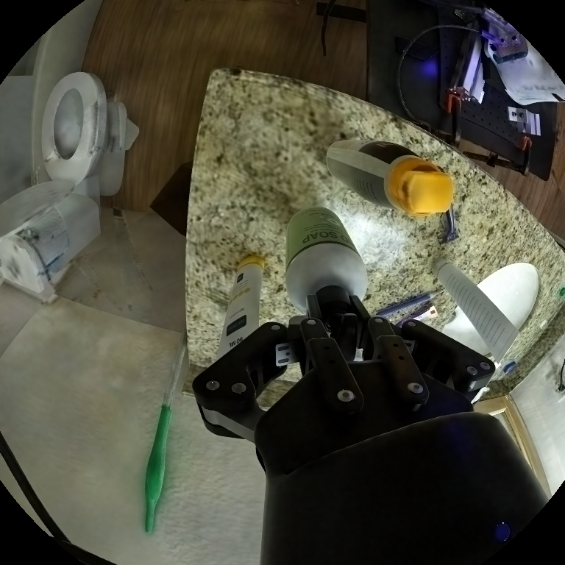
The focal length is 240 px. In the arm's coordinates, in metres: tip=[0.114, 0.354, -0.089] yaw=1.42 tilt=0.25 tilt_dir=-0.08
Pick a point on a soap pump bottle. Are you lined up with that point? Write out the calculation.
Soap pump bottle: pixel (328, 249)
Spot straight below the gripper: (330, 303)
Gap right in the image ≈ -0.002 m
Gap up in the image ≈ 0.036 m
Image right, in the arm's axes = (cos(yaw), sin(yaw)) = (cos(1.42), sin(1.42)) = (0.150, 0.989)
Image up, in the arm's axes = (-sin(yaw), cos(yaw)) = (-0.989, 0.150)
Move = gap right × image right + gap up × image up = -0.002 × (0.150, 0.989) + 0.036 × (-0.989, 0.150) = (-0.036, 0.003) m
Target = tip + move = (0.114, 0.354) + (-0.036, 0.003) = (0.078, 0.357) m
Length of the move = √((-0.036)² + 0.003²) = 0.036 m
Lined up (within 0.02 m)? 0.036 ≥ 0.02, so no
